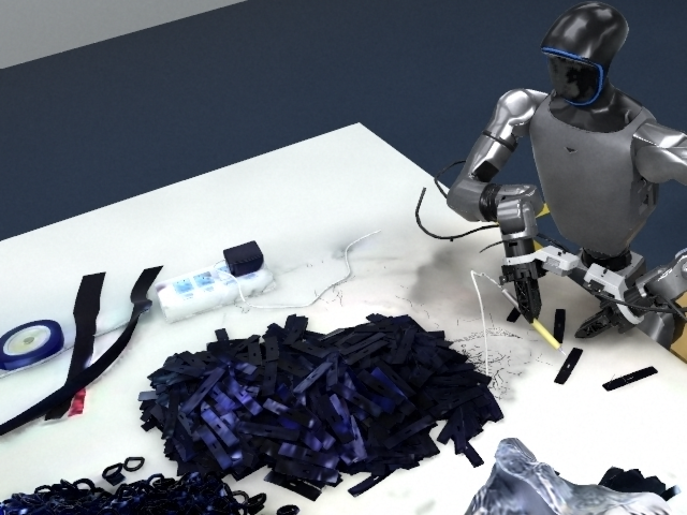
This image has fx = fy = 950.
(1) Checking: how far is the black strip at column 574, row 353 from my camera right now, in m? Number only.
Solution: 1.59
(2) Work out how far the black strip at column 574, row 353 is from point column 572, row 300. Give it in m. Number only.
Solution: 0.15
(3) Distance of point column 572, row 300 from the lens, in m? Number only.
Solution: 1.71
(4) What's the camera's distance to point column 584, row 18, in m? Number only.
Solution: 1.48
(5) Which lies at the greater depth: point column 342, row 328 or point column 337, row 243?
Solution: point column 337, row 243
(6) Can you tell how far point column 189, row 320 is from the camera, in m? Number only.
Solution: 1.83
